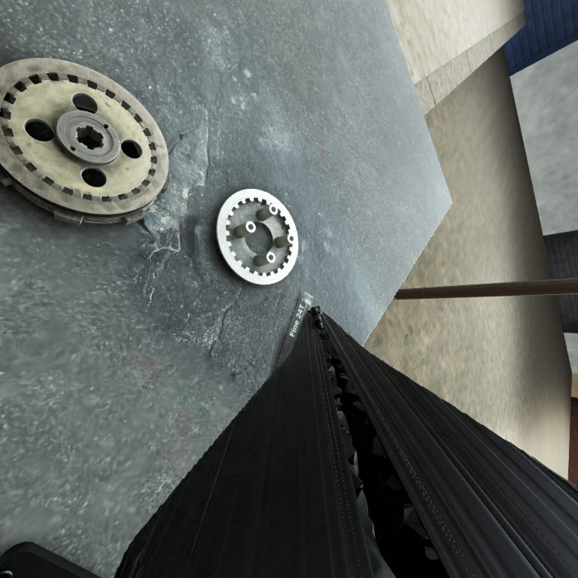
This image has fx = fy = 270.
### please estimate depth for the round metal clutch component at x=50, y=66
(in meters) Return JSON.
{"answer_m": 0.186}

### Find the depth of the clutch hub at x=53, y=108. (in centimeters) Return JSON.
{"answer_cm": 18.6}

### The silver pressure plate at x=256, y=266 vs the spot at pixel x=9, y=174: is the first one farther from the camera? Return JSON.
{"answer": true}

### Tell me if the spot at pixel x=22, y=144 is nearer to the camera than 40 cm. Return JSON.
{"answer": true}

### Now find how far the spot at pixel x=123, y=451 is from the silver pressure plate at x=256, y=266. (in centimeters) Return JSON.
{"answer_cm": 20.8}

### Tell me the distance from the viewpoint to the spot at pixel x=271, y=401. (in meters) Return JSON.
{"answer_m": 0.040}

